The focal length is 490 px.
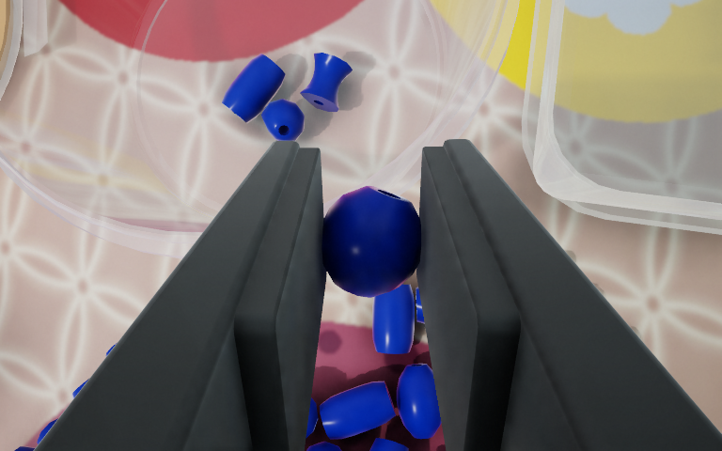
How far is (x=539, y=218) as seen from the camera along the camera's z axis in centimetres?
18.0

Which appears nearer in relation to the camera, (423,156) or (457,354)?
(457,354)

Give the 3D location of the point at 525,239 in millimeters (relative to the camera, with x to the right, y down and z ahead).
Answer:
(15, 1, 44)

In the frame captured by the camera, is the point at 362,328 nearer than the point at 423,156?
No

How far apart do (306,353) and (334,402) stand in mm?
120

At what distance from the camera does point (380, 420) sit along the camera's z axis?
6.42 inches

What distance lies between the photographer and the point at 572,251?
0.582 feet

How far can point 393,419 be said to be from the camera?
6.95 inches

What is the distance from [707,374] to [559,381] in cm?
18.0

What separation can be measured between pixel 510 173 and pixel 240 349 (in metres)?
0.163

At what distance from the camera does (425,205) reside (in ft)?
0.222

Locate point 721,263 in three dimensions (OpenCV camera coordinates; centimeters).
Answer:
(12.6, 1.3, 17.2)

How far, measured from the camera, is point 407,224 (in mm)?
70

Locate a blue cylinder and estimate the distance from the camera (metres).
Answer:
(395, 329), 0.167 metres

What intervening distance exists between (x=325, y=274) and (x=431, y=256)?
0.023m

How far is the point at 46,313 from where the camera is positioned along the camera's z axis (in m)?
0.194

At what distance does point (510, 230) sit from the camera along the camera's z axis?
0.046 m

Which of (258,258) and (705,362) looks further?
(705,362)
